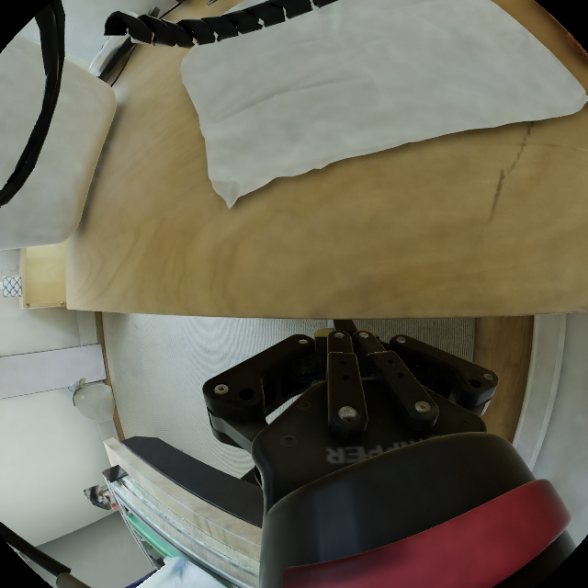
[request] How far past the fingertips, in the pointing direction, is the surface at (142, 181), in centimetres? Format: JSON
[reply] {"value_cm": 3.4}
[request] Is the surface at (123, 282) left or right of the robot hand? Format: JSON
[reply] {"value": "left"}
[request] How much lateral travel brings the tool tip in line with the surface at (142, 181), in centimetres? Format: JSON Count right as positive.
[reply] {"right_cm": -14.7}
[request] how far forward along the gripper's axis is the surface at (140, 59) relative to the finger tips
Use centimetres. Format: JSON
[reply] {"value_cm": 15.3}
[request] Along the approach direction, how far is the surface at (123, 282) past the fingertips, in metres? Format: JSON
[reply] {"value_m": 0.018}
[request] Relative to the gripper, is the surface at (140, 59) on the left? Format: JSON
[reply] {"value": true}
